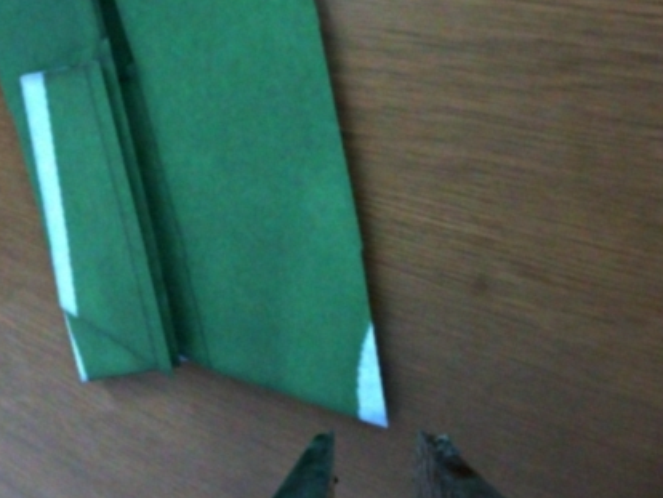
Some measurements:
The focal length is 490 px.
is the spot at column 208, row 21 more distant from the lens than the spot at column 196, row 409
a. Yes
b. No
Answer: b
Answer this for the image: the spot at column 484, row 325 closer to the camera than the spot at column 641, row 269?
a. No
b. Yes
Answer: a
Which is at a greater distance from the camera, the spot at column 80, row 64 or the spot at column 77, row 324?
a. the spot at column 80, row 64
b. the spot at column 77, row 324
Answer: b
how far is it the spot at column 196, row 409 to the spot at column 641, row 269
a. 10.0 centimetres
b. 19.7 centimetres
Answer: b
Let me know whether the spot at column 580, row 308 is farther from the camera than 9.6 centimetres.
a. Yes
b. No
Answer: a
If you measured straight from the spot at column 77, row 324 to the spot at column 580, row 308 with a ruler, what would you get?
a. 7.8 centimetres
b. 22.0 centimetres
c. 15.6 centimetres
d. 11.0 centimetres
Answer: b
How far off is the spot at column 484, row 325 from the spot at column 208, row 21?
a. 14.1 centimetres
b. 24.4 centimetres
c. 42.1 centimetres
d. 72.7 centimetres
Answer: a
